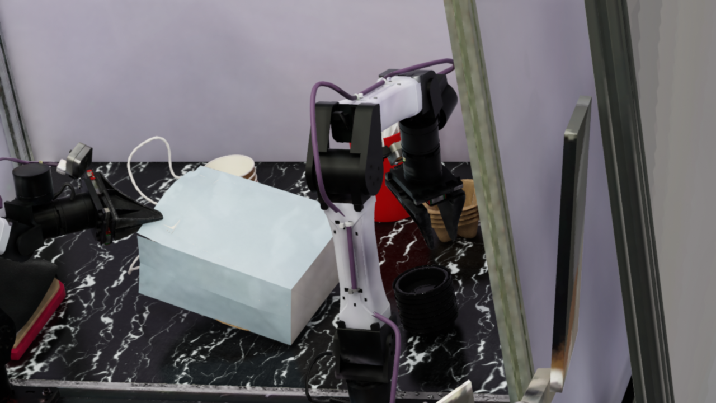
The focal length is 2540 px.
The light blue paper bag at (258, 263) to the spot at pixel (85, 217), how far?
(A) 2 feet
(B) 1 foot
B
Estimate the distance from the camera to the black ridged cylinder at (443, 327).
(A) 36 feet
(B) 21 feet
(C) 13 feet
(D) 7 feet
C
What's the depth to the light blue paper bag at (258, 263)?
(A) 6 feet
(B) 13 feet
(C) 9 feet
B
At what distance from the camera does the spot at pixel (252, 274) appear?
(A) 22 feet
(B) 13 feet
B
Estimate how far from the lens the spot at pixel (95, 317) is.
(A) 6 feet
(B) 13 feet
B
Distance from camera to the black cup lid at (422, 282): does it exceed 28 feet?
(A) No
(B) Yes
A
